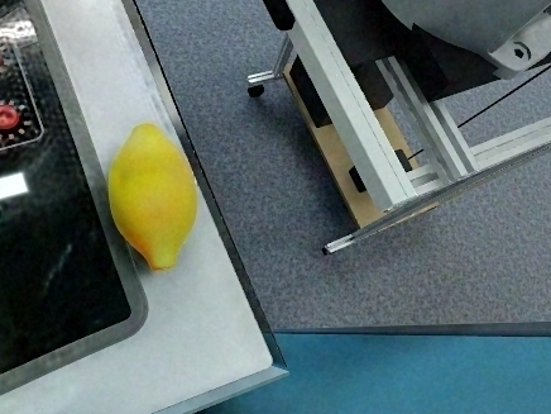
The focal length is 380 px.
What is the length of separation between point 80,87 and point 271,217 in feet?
2.31

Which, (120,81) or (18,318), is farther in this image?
(120,81)

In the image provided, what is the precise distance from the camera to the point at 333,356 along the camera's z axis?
0.35 m

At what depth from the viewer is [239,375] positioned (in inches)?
7.18

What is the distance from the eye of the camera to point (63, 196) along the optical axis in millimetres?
183

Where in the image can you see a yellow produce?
(140,215)

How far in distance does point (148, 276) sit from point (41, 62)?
0.419 ft

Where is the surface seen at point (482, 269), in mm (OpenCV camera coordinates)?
(537, 161, 999)

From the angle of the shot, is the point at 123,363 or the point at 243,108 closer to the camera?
the point at 123,363

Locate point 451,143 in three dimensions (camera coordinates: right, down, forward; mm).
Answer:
(131, -47, 286)

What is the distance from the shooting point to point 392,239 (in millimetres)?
959

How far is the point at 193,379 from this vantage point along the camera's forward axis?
17.7 cm

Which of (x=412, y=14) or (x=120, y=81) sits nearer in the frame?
(x=120, y=81)

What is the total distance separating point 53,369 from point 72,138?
10.9cm

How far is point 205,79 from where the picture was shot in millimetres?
968

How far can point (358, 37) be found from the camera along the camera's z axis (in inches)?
11.16

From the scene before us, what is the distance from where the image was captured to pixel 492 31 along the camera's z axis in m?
0.26

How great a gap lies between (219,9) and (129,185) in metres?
1.04
